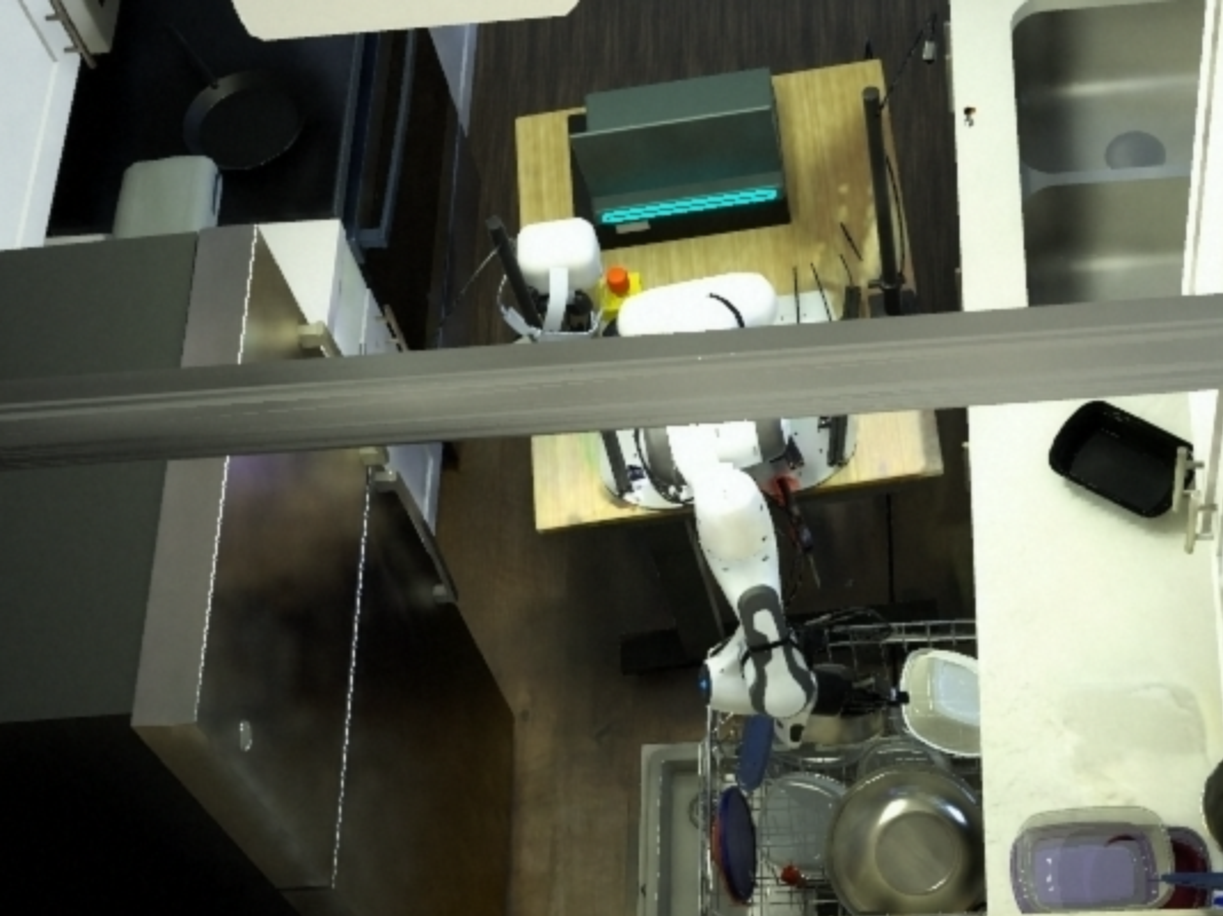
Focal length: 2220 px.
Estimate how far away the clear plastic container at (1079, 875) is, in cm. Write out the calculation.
Actual size ≈ 22.0 cm
Opposite edges: (1017, 861), (1172, 857)
Size in the image = sqrt((1172 - 1017)^2 + (861 - 857)^2) = 155 px
Distance = focal length * actual size / size in the image = 2220 * 22.0 / 155 = 315.1 cm
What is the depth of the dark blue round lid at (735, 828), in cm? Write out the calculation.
Actual size ≈ 19.0 cm
Opposite edges: (730, 786), (745, 902)
Size in the image = sqrt((745 - 730)^2 + (902 - 786)^2) = 117 px
Distance = focal length * actual size / size in the image = 2220 * 19.0 / 117 = 360.5 cm
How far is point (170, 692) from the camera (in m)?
2.667
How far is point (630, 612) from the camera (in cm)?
458.2
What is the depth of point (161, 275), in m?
2.990
